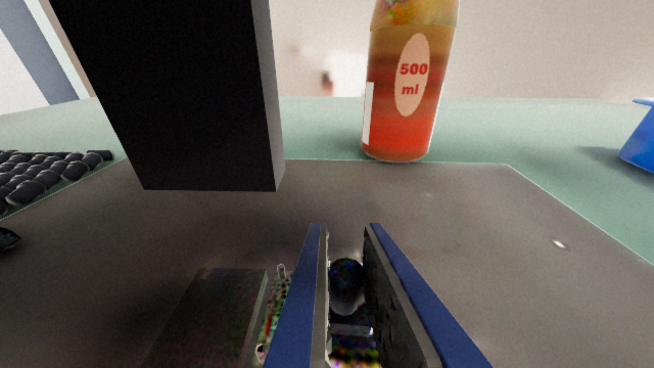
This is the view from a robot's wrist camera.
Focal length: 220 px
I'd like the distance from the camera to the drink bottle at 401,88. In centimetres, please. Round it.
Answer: About 18cm from the camera.
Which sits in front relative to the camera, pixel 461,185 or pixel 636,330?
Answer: The closer one is pixel 636,330.
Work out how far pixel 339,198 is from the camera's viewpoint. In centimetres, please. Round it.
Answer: Its depth is about 17cm.
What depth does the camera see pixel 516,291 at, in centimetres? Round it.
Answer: Its depth is about 10cm.
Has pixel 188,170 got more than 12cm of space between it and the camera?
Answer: Yes
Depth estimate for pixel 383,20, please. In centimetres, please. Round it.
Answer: Approximately 17cm.
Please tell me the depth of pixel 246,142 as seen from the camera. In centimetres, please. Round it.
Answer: I'd say 16cm.
